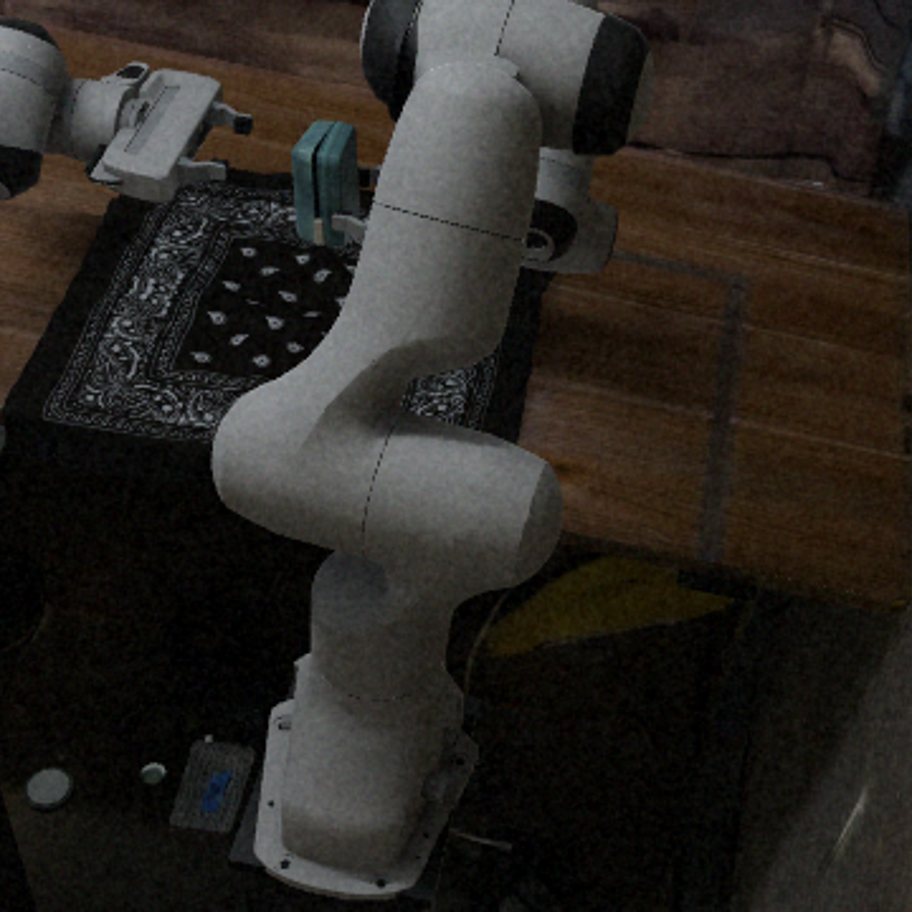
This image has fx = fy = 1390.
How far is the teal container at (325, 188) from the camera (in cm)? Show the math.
Actual size ≈ 13.1 cm
Opposite edges: (322, 121), (328, 245)
Apparent size = sqrt((328 - 322)^2 + (245 - 121)^2) = 124 px
Depth = focal length * actual size / apparent size = 1390 * 13.1 / 124 = 146.8 cm
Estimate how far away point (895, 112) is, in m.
1.86
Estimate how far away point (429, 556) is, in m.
0.96
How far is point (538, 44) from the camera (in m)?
0.98
